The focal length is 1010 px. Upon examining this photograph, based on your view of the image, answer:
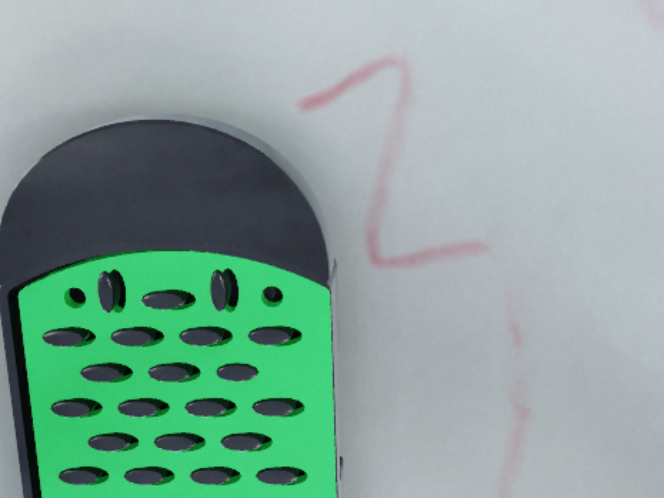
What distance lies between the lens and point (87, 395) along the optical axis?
20.4 cm

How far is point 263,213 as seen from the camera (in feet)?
0.628

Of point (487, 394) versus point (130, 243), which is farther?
point (487, 394)

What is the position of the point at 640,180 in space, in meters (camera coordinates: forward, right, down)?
(0.205, 0.063, -0.014)

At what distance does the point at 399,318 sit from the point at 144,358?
5.4 cm

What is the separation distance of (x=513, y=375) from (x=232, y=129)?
8.1 cm

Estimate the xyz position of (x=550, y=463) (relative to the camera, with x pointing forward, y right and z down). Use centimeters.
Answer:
(22.2, 4.8, 4.7)

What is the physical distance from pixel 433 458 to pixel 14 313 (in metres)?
0.094

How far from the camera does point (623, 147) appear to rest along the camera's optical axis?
8.01 inches

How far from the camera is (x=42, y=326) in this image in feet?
0.658

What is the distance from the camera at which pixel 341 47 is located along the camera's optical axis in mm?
202

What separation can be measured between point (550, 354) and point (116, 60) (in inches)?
4.31

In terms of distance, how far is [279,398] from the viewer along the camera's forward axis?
201 mm

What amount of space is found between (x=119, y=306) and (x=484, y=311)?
0.249ft

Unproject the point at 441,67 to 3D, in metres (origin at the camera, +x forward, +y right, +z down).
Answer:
(0.202, 0.022, -0.036)

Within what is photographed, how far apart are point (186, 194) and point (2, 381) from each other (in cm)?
7.0

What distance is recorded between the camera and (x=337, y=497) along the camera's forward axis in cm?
20.6

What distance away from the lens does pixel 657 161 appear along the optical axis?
204 mm

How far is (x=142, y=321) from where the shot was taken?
0.652ft
